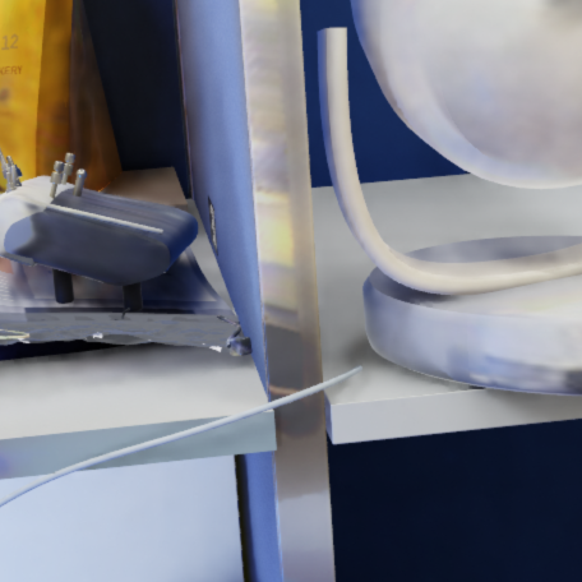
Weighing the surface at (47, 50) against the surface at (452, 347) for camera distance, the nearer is the surface at (452, 347).
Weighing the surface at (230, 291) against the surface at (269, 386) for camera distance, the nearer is the surface at (269, 386).
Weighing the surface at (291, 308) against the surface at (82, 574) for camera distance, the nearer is the surface at (291, 308).
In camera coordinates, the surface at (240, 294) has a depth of 43.2 inches.
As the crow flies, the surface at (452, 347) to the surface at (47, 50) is 18.8 inches.
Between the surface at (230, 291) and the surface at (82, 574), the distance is 9.1 inches.
